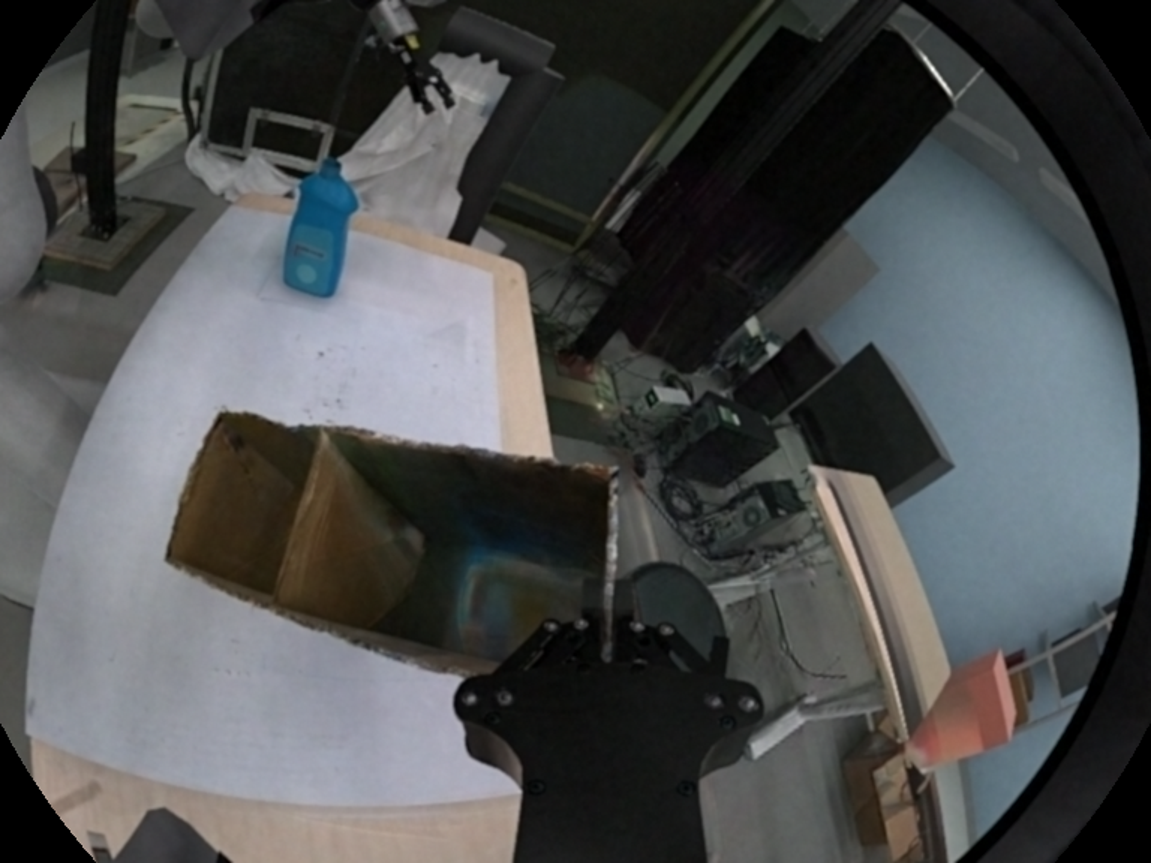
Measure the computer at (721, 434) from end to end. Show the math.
Actual size ≈ 44.8 cm
Edge pixels: (669, 473), (755, 410)
Apparent size = √((755 - 669)² + (473 - 410)²) = 107 px
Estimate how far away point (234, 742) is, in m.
0.221
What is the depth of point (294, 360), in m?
0.457
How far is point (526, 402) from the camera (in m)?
0.642
